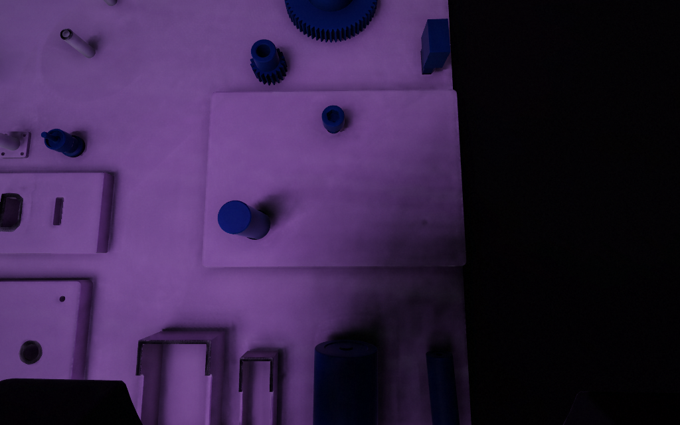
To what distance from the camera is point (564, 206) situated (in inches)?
8.03

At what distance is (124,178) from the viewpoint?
204 millimetres

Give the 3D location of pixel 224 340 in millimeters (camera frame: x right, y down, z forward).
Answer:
(-68, 75, 190)

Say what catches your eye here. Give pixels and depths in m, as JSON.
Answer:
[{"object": "blue block", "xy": [438, 49], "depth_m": 0.184}, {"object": "small blue toothed cylinder", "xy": [265, 62], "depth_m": 0.192}, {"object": "blue stepped cylinder", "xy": [72, 144], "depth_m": 0.198}, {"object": "large blue cylinder", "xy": [342, 384], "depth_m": 0.154}, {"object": "thin blue rod", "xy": [437, 386], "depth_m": 0.172}]

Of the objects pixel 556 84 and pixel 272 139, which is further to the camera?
pixel 556 84

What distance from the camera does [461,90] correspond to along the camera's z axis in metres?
0.21

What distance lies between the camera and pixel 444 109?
0.19 m

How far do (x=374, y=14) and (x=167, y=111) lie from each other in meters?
0.15

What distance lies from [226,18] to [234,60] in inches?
1.24

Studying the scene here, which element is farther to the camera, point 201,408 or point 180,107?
point 180,107

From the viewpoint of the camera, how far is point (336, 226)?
7.26 inches

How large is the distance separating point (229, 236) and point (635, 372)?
0.824 feet

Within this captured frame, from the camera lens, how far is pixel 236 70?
213mm

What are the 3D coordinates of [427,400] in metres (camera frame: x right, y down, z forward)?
(0.050, 0.108, 0.184)

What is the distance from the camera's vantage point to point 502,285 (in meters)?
0.20

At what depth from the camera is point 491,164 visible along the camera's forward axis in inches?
8.20

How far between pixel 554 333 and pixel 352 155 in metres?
0.16

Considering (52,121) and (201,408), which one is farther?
(52,121)
